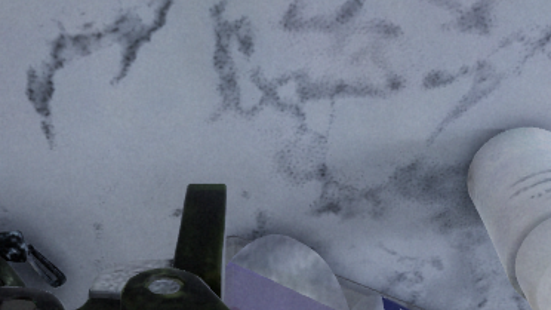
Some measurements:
Is the spot at pixel x=208, y=144 less than 700 mm from the camera? Yes or no? Answer: yes
how far away is the white pill bottle at x=514, y=174 from the camera in this shot
Reply in plain English. Answer: Maybe 385 mm.
Is it more than 700 mm from the camera to the spot at pixel x=339, y=106? Yes or no? Answer: no
Give the 3D distance separating the white pill bottle at x=514, y=174 and the spot at pixel x=86, y=114. Reply in plain English. Answer: ~196 mm
